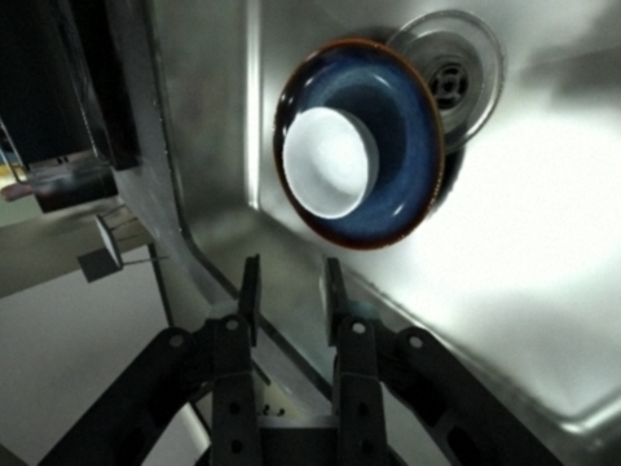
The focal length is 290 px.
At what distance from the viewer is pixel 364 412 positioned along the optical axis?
0.259 ft

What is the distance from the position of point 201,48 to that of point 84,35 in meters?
0.145

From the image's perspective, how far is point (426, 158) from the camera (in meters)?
0.285

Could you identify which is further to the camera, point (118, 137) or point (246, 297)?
point (118, 137)

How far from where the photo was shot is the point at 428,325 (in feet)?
1.191

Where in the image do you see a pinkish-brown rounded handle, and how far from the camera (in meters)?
[13,192], 0.359 meters

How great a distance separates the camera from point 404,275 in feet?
1.191

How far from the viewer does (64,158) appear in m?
0.431

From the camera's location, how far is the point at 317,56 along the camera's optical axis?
30.8 cm

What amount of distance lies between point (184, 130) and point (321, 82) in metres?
0.198

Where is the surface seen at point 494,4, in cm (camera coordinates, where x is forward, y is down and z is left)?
(22.5, -16.5, -13.1)

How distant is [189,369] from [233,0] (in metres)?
0.425

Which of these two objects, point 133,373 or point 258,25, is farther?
point 258,25

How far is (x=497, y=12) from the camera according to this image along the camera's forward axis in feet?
0.743

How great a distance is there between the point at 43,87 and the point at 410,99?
0.434 m

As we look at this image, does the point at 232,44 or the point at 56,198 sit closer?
the point at 232,44

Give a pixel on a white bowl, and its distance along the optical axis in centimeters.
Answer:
(342, 181), 36.0 centimeters

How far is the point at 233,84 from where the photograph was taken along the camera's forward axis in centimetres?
40.5

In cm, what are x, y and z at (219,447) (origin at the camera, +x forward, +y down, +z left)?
(6.9, 5.2, 2.3)
